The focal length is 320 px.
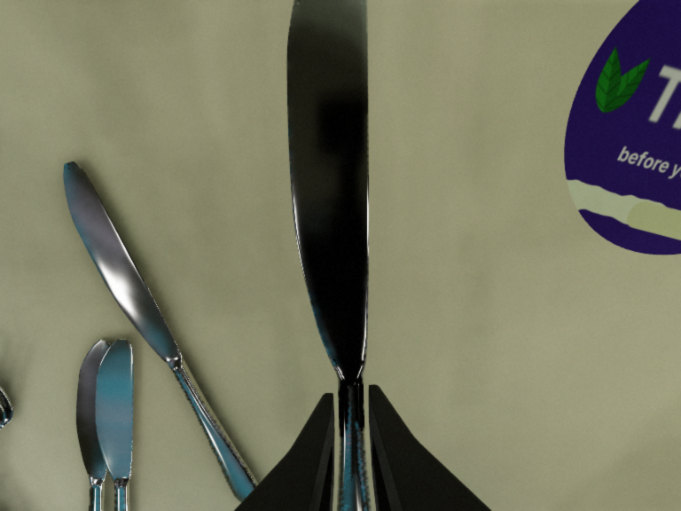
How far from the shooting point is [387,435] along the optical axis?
7.3 centimetres

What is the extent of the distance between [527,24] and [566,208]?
79mm

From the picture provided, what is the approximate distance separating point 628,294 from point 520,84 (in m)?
0.120

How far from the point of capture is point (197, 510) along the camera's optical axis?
0.224m

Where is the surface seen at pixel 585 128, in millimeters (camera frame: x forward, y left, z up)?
(138, -104, 54)

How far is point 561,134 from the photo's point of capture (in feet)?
0.456

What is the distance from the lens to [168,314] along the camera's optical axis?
0.560 ft

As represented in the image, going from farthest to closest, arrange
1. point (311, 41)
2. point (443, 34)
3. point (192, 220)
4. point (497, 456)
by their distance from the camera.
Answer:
point (497, 456) → point (192, 220) → point (443, 34) → point (311, 41)

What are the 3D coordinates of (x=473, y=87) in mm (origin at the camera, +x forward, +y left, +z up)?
(133, -54, 69)

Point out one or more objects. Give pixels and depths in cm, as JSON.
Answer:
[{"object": "silver knife", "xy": [327, 263], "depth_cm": 8.7}]

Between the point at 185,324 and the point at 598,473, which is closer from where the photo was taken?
the point at 185,324

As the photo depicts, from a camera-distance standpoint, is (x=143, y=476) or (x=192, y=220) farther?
(x=143, y=476)

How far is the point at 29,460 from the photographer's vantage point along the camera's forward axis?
0.685 ft

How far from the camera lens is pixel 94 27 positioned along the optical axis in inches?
4.99

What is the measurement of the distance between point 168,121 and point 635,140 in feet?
0.659

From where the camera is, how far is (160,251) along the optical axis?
15.9 centimetres

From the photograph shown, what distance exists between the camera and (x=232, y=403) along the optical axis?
0.191m

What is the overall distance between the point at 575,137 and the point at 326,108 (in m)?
0.124
